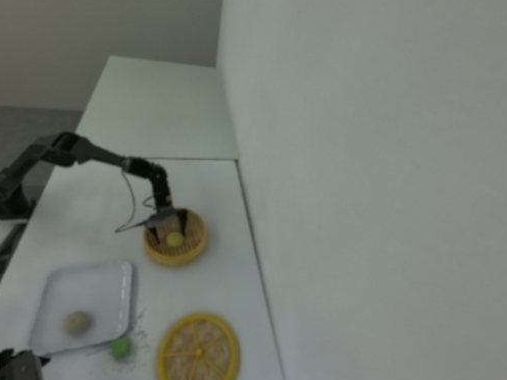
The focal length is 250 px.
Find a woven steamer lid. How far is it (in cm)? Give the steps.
Position in the image: (185, 354)
Edges: (156, 360), (237, 360)
Apparent size = 237 - 156 = 81 px
Actual size ≈ 21.2 cm
Depth = focal length * actual size / apparent size = 250 * 21.2 / 81 = 65.4 cm
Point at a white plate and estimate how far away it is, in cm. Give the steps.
Position in the image: (60, 295)
Edges: (74, 266), (84, 346)
Apparent size = sqrt((84 - 74)^2 + (346 - 266)^2) = 81 px
Actual size ≈ 23.1 cm
Depth = focal length * actual size / apparent size = 250 * 23.1 / 81 = 71.3 cm
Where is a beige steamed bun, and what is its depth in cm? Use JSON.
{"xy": [73, 319], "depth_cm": 65.9}
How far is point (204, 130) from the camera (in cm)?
146.8
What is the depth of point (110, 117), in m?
1.384
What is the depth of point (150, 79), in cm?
177.9
